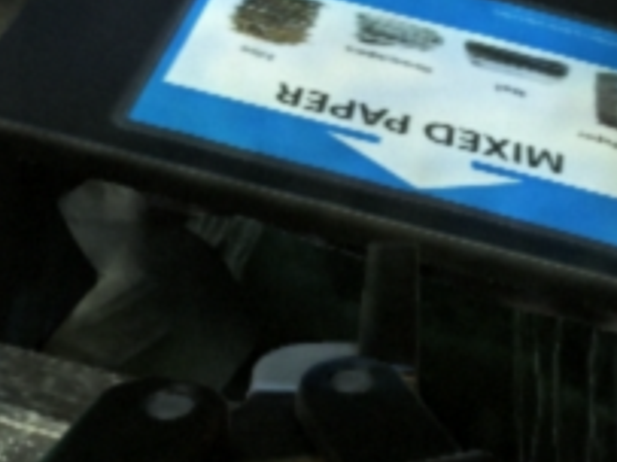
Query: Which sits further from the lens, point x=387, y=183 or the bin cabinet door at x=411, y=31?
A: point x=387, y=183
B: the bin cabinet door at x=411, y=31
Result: B
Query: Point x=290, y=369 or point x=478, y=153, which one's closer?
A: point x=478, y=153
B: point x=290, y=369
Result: B
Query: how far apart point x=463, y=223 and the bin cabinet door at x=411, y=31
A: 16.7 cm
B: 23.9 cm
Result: A
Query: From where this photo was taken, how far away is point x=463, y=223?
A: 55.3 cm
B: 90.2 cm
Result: A
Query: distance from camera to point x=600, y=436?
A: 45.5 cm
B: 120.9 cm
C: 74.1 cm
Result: C
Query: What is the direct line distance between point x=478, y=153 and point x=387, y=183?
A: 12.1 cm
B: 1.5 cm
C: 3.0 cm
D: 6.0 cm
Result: D
